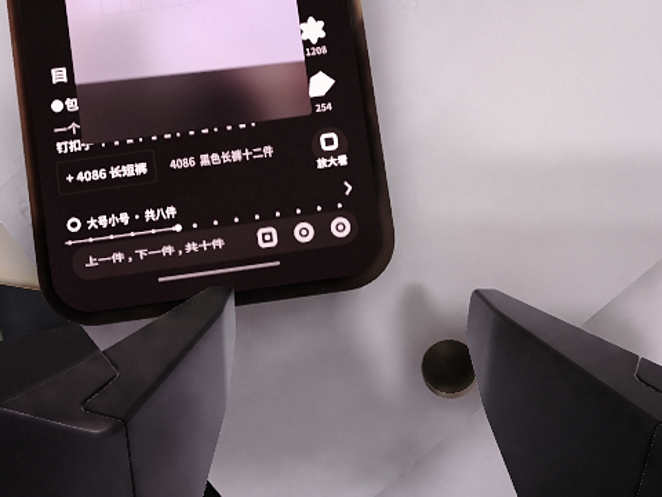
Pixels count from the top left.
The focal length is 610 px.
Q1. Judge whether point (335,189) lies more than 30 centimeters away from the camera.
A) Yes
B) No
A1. B)

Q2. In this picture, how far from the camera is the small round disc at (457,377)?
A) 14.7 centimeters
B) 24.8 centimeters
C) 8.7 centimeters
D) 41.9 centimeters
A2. A)

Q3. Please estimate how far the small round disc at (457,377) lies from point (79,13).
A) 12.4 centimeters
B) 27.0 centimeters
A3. A)

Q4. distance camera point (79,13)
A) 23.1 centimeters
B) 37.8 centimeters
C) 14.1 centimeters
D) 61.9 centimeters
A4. C)

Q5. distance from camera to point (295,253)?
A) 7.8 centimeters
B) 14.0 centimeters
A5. B)

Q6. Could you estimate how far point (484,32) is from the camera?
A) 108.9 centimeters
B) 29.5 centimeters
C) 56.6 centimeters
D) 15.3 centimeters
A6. D)

